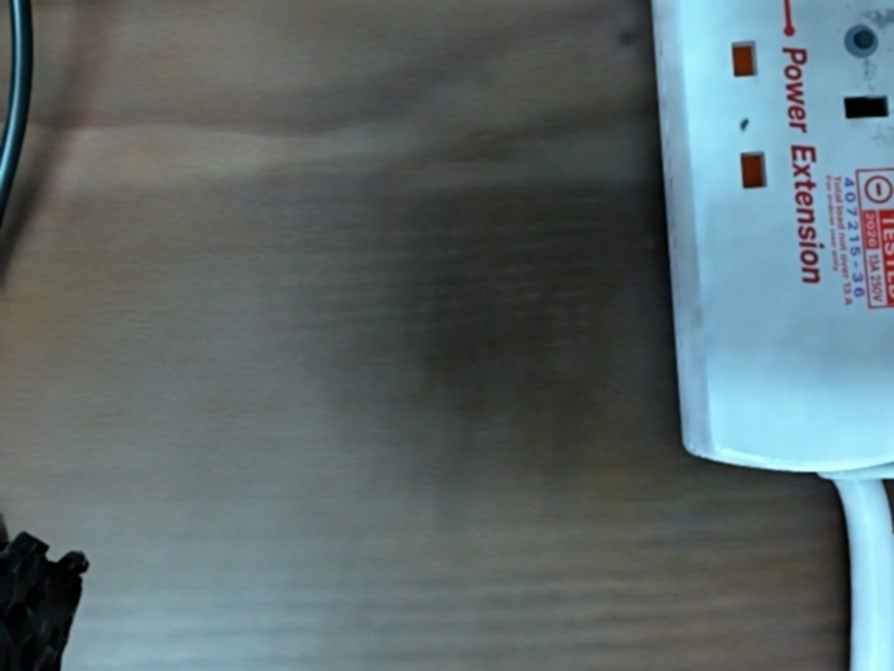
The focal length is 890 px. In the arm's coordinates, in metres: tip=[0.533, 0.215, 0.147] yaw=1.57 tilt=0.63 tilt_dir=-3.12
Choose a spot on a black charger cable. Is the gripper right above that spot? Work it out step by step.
Black charger cable: pixel (14, 141)
Where the gripper would land: (483, 497)
Offset right in the image ≈ -0.096 m
Offset up in the image ≈ 0.079 m
Image right, in the arm's axes = (cos(yaw), sin(yaw)) = (cos(1.57), sin(1.57)) = (0.001, 1.000)
Image up, in the arm's axes = (-sin(yaw), cos(yaw)) = (-1.000, 0.001)
Move = offset right × image right + offset up × image up = -0.096 × (0.001, 1.000) + 0.079 × (-1.000, 0.001) = (-0.079, -0.096) m
New position = tip + move = (0.533, 0.215) + (-0.079, -0.096) = (0.454, 0.119) m
Length of the move = √((-0.079)² + (-0.096)²) = 0.124 m
Lined up (within 0.02 m)? 0.124 ≥ 0.02, so no
